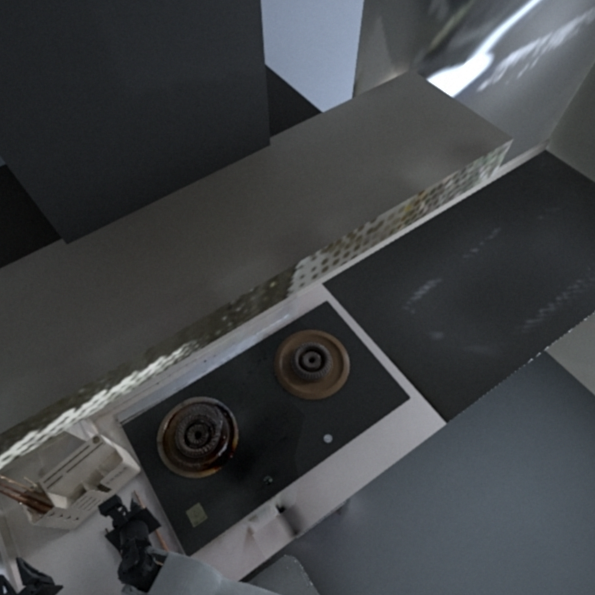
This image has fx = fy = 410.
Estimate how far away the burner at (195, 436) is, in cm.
110.9
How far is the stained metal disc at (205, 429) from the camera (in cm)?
110.2
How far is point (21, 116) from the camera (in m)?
0.38
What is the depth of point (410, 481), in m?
1.89
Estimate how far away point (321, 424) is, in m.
1.15
